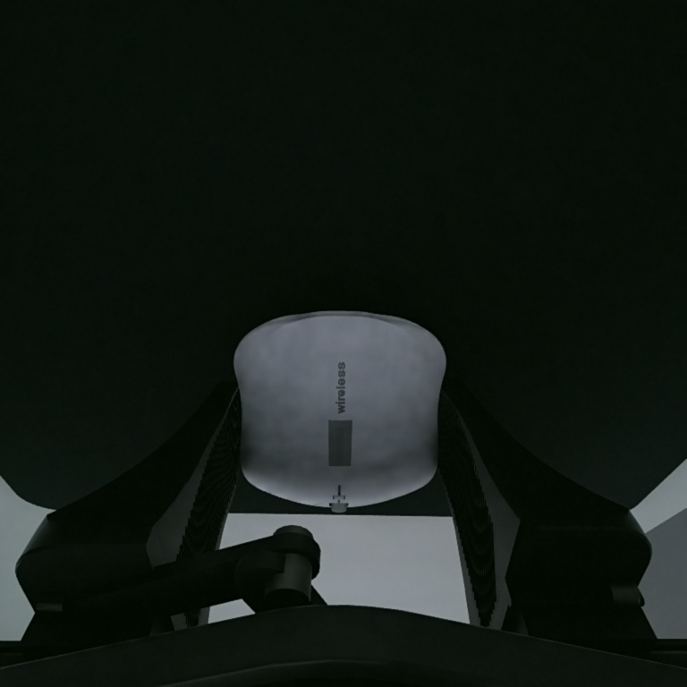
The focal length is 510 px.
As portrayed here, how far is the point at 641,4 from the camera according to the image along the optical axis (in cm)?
10.3

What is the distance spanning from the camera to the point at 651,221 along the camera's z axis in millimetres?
141

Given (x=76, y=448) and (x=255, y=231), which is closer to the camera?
(x=255, y=231)

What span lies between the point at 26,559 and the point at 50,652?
0.063ft

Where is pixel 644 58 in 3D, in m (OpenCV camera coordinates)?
(0.065, -0.061, 0.111)

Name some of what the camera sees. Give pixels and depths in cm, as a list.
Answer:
- grey mouse (351, 397): 12.0 cm

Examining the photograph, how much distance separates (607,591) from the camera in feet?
0.301

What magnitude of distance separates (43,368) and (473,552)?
156 millimetres

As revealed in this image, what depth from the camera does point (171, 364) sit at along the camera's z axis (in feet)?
0.597

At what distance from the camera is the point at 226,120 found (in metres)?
0.119

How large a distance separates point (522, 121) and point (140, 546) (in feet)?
0.392

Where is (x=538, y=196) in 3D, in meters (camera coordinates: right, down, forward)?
(0.051, -0.039, 0.135)

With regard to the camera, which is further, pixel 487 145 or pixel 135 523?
pixel 487 145

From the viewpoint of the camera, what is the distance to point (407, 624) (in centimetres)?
6.9

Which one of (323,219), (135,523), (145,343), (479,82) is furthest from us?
(145,343)

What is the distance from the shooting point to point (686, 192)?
135 millimetres

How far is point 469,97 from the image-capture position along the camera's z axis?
0.116 m

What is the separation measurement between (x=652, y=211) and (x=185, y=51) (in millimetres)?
123
